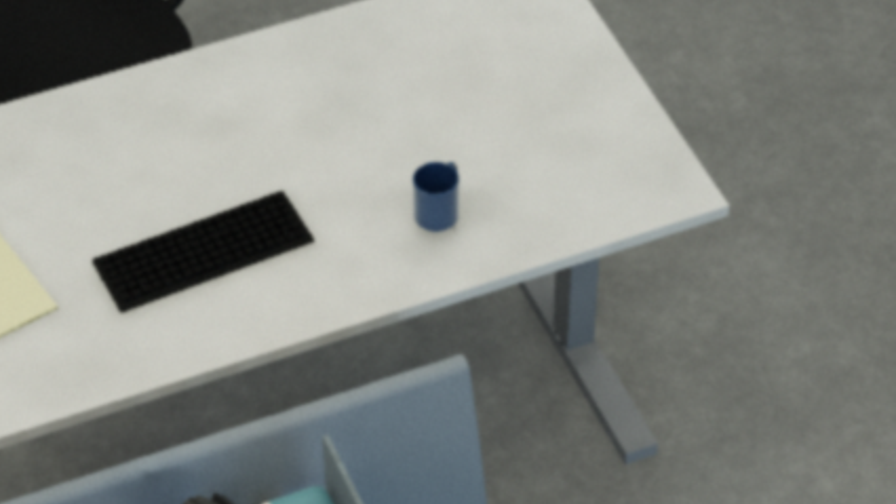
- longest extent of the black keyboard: 0.4 m
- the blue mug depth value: 4.2 m
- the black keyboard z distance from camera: 4.2 m
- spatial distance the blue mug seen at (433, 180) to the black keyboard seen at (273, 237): 0.3 m
